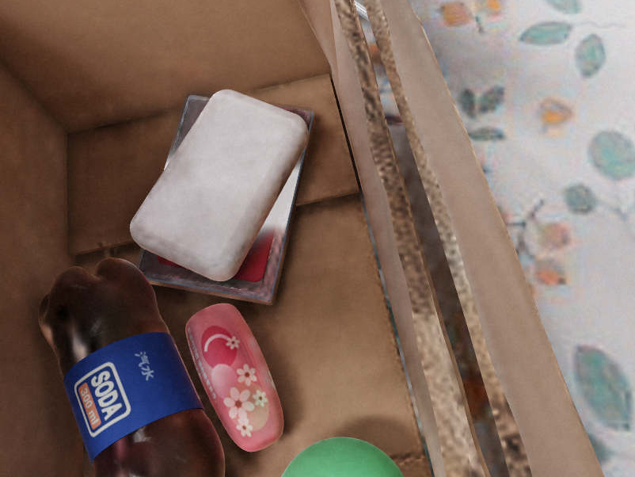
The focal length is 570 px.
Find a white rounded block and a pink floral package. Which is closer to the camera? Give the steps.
White rounded block: pixel (228, 181), depth ≈ 32.0 cm
Pink floral package: pixel (261, 415), depth ≈ 27.8 cm
Depths: 27.8 < 32.0
Answer: pink floral package
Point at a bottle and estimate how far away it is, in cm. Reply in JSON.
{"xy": [140, 412], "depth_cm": 25.8}
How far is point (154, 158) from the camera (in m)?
0.373
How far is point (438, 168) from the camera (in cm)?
20.9
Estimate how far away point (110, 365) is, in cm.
26.7
